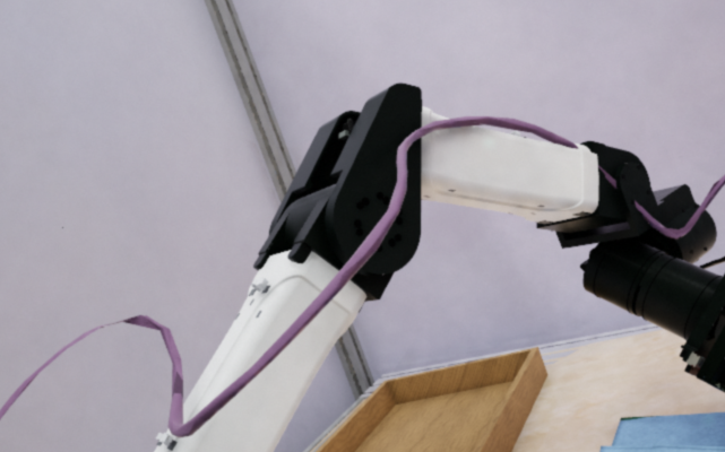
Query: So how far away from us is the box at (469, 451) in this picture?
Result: 75.5 cm.
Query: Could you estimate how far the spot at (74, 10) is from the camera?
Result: 90.4 cm.
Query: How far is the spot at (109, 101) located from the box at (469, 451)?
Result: 59.7 cm.
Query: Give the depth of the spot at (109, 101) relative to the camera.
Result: 91.0 cm.
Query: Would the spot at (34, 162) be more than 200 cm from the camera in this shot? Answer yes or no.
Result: No.
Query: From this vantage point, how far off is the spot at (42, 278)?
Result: 75.9 cm.
